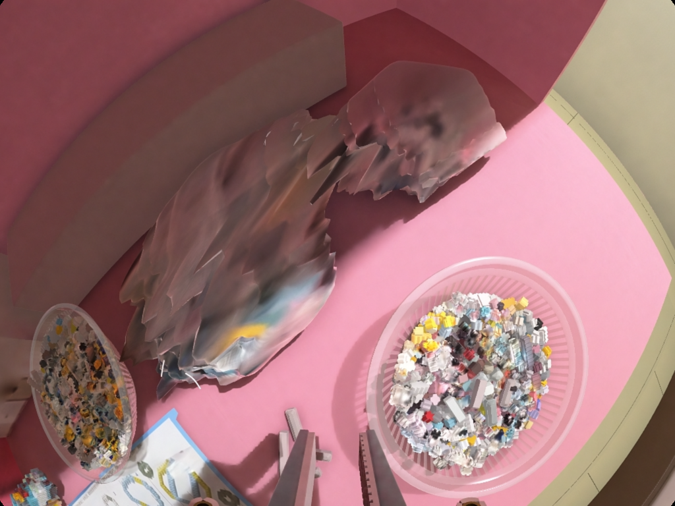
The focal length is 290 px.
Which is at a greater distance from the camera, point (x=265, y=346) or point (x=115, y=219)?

Of point (x=265, y=346) and point (x=115, y=219), the one farther from the camera is point (x=115, y=219).

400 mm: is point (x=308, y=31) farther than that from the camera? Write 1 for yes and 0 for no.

0

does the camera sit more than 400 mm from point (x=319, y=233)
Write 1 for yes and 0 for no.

0

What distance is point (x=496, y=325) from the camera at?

The photo places point (x=496, y=325) at a depth of 171 mm.

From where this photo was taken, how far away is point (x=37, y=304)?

The z-distance from the camera to point (x=37, y=304) is 169 mm.

